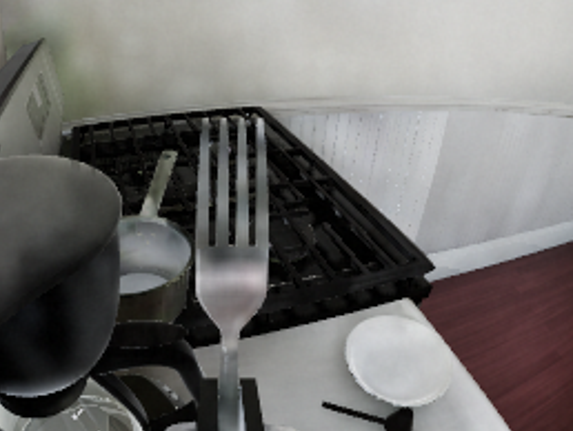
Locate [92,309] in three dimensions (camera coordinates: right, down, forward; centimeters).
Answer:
(-9.1, 4.5, 18.3)

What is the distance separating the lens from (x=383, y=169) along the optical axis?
1.603 metres

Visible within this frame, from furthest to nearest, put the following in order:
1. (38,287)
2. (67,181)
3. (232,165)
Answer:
(232,165) → (67,181) → (38,287)

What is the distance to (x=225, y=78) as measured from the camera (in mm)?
1199

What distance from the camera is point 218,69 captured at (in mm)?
1176

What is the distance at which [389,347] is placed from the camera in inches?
20.52

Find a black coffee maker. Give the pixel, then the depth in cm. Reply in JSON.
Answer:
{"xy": [36, 287], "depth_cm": 14.0}

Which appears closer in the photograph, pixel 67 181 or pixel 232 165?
pixel 67 181

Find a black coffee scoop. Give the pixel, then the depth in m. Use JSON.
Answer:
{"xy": [400, 429], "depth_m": 0.410}

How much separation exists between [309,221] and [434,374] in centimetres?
40.9

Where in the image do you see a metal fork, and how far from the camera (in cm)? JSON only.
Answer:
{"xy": [243, 283], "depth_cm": 14.9}

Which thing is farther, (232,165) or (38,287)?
(232,165)

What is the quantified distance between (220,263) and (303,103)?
1.221 m

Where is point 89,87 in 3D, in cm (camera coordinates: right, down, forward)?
(-52.7, -36.1, 104.3)

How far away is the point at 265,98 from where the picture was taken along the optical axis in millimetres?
1286

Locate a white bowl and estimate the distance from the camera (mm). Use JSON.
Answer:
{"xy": [394, 345], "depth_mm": 523}

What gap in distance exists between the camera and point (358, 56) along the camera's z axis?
1.336m

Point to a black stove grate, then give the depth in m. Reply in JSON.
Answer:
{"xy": [398, 272], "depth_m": 0.609}

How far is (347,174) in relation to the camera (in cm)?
154.6

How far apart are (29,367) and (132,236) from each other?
1.219 ft

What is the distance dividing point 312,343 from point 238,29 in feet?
3.078

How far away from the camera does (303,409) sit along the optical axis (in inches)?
17.23
